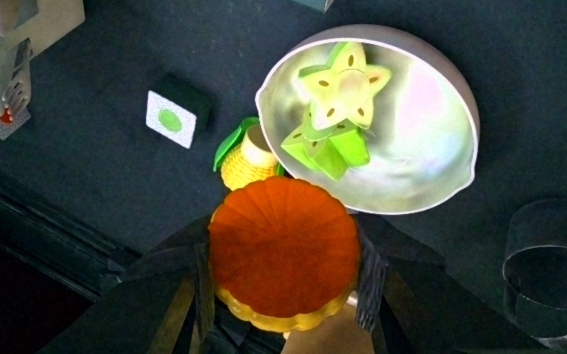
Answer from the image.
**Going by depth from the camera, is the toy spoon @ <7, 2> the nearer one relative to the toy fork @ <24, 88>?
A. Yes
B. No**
A

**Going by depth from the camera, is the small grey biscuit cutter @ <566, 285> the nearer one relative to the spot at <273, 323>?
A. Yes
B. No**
B

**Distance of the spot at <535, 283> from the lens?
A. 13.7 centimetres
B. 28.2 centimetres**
B

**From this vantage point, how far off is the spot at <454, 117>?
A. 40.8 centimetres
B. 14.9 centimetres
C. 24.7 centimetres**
C

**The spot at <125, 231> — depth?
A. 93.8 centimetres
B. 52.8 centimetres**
B

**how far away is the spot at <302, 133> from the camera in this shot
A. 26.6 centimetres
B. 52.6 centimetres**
A

